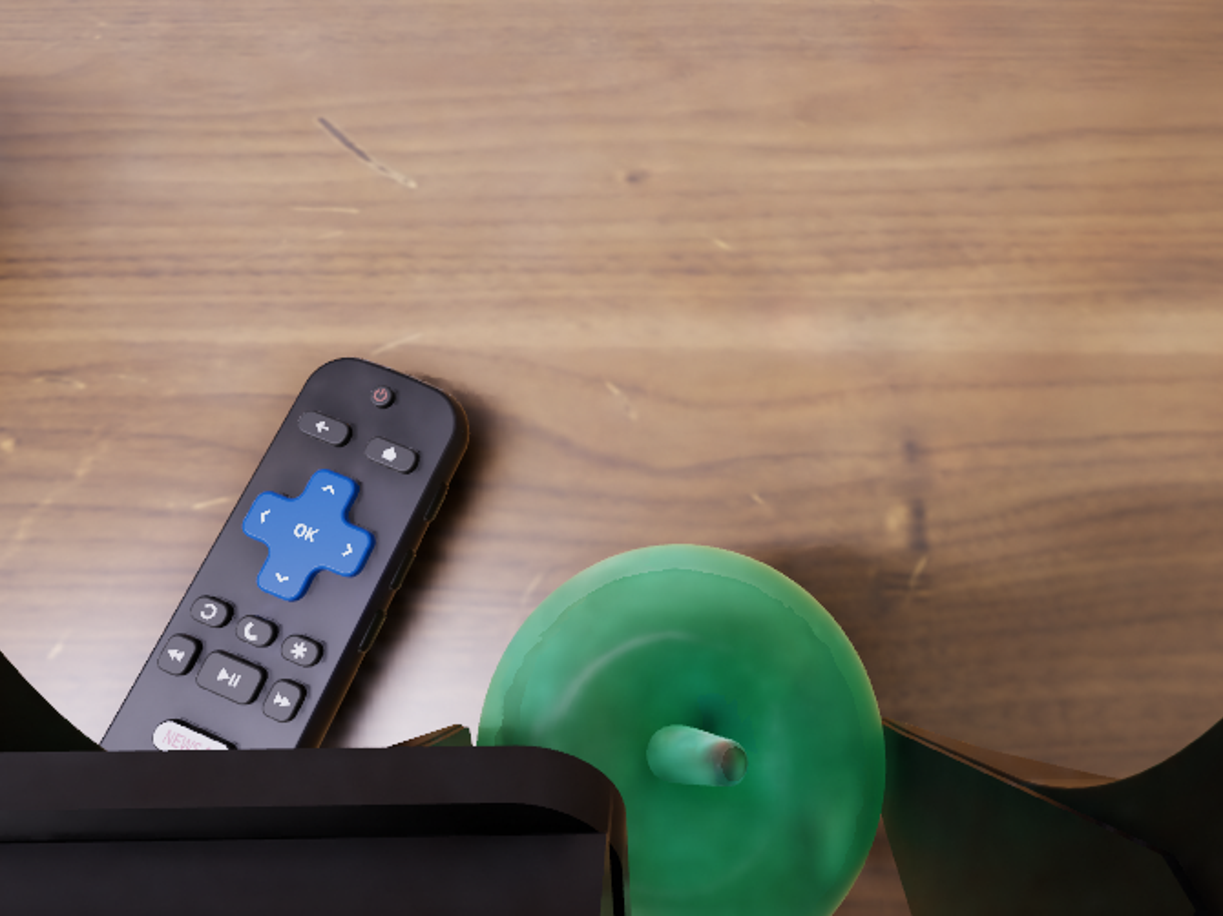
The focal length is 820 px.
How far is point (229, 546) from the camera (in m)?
0.185
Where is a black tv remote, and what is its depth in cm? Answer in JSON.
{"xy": [309, 592], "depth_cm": 18.3}
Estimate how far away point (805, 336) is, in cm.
22.5
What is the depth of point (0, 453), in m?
0.211
